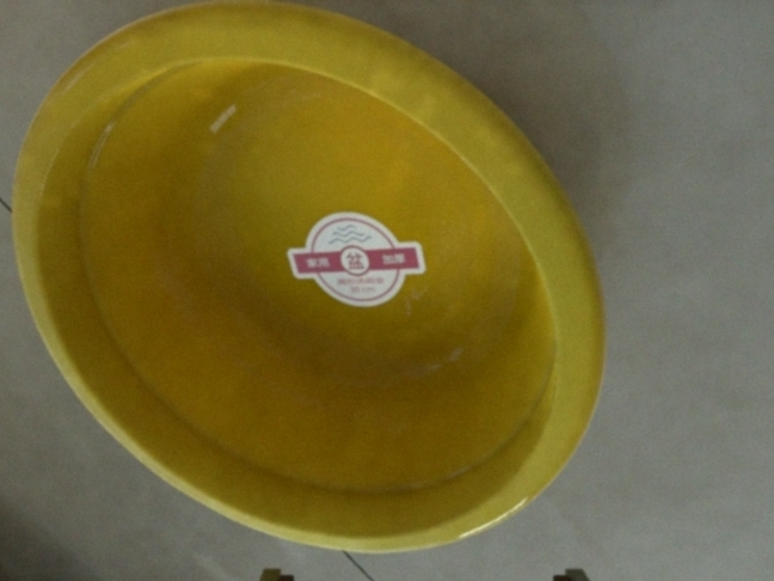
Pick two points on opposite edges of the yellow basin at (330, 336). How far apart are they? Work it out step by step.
Real size ≈ 28.7 cm
Opposite edges: (44, 98), (574, 452)
Size in pixels = √((574 - 44)² + (452 - 98)²) = 637 px
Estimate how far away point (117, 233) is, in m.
0.458
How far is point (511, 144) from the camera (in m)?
0.310
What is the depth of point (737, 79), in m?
0.382
